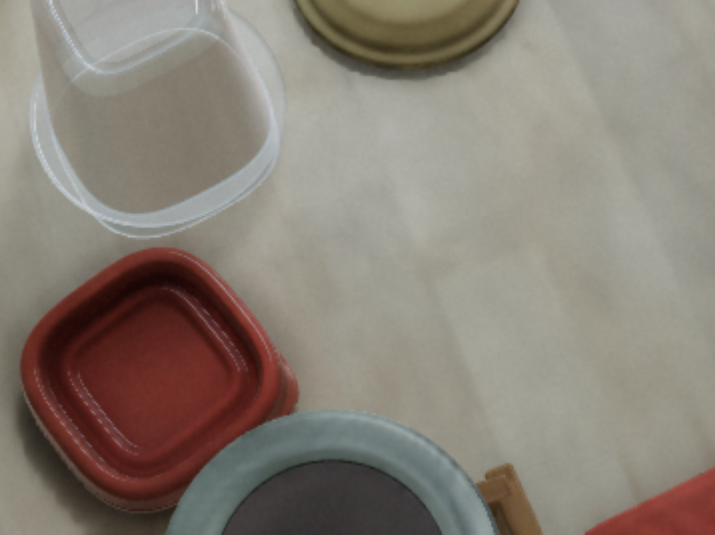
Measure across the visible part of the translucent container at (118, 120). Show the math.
Actual size ≈ 7.4 cm
Edges: (32, 135), (251, 25)
Size in pixels = √((251 - 32)² + (135 - 25)²) = 245 px
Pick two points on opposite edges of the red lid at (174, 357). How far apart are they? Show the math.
Actual size ≈ 6.7 cm
Edges: (58, 451), (243, 302)
Size in pixels = √((243 - 58)² + (451 - 302)²) = 238 px
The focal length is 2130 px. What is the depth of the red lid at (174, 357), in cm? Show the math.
Depth = focal length × actual size / size in pixels = 2130 × 6.7 / 238 = 60.0 cm
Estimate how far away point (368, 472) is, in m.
0.391
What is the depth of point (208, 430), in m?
0.598
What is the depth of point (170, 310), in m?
0.617
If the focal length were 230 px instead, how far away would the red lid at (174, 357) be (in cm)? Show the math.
Depth = focal length × actual size / size in pixels = 230 × 6.7 / 238 = 6.5 cm
